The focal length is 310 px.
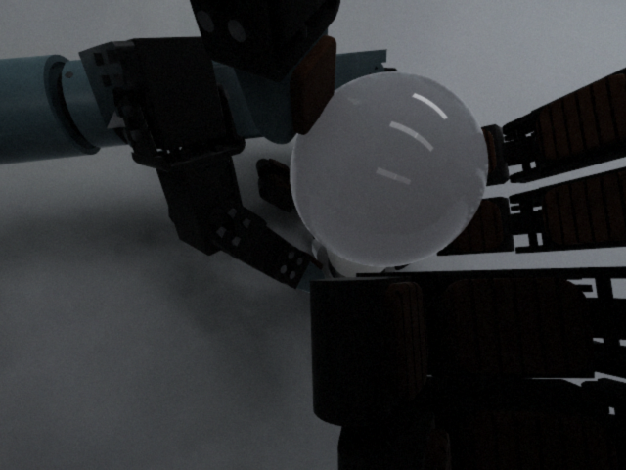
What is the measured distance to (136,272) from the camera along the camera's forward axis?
21.9 centimetres

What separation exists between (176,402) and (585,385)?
0.611 ft

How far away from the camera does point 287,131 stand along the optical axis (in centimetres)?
8.3

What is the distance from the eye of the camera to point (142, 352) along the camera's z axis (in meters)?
0.192

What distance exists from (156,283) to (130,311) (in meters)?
0.024

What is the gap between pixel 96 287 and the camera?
0.213m

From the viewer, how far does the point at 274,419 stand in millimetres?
173

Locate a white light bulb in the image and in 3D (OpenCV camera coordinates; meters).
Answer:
(415,149), at (0.024, -0.020, 0.075)

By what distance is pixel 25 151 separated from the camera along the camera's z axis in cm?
14.7

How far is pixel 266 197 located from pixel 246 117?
0.265ft

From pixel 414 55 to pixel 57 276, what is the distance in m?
0.387

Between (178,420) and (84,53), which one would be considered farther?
(178,420)

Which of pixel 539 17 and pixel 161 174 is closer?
pixel 161 174

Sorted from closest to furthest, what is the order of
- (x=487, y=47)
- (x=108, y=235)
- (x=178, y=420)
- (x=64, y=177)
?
1. (x=178, y=420)
2. (x=108, y=235)
3. (x=64, y=177)
4. (x=487, y=47)

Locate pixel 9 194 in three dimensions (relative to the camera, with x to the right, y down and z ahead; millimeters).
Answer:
(-260, -34, 256)

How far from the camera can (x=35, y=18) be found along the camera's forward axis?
1.330 feet

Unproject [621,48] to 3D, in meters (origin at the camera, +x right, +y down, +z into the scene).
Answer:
(0.317, -0.192, 0.337)

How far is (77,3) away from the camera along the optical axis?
1.385 feet
